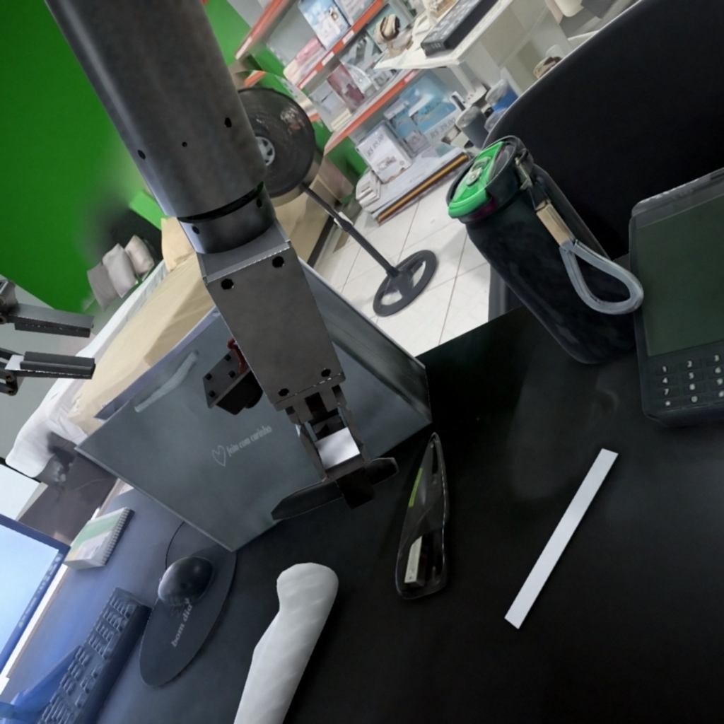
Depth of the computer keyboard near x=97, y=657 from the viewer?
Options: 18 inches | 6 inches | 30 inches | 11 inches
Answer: 30 inches
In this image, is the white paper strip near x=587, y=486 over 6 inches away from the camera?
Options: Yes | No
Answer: Yes
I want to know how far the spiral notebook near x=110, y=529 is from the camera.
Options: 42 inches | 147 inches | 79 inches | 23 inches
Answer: 42 inches
